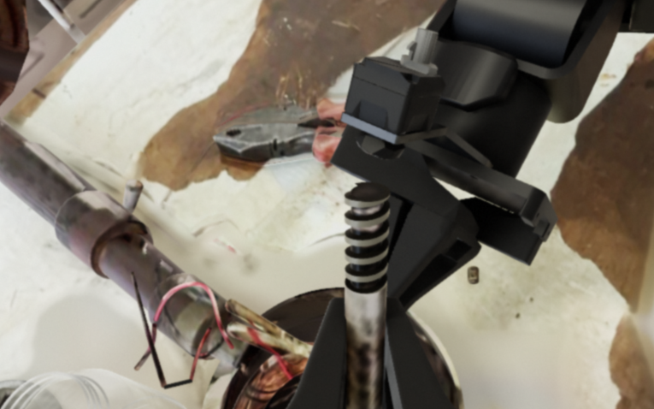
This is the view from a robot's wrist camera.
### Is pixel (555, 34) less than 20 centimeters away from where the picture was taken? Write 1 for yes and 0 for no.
0

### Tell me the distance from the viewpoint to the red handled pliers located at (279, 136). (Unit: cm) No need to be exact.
48 centimeters.

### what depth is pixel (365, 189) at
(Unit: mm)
Its depth is about 106 millimeters.

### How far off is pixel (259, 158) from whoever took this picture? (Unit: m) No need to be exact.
Maybe 0.47 meters.

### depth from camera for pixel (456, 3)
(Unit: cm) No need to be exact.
Around 28 centimeters.

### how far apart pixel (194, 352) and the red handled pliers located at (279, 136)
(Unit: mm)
Best guess: 199 millimeters.

